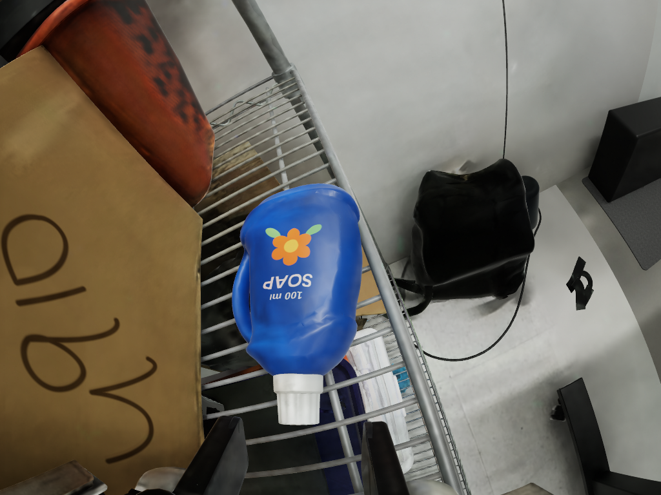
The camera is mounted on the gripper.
please estimate depth for the blue soap bottle near [308, 298]
Use a full sentence. Answer: The estimated depth of the blue soap bottle near [308, 298] from the camera is 13.4 cm.
please estimate depth for point [221, 434]
Use a full sentence. Answer: The estimated depth of point [221, 434] from the camera is 7.1 cm.
please estimate depth for point [249, 148]
Use a full sentence. Answer: The estimated depth of point [249, 148] from the camera is 29.5 cm.
please estimate depth for point [155, 32]
Use a full sentence. Answer: The estimated depth of point [155, 32] from the camera is 20.4 cm.
please estimate depth for point [146, 196]
Use a full sentence. Answer: The estimated depth of point [146, 196] from the camera is 18.8 cm.
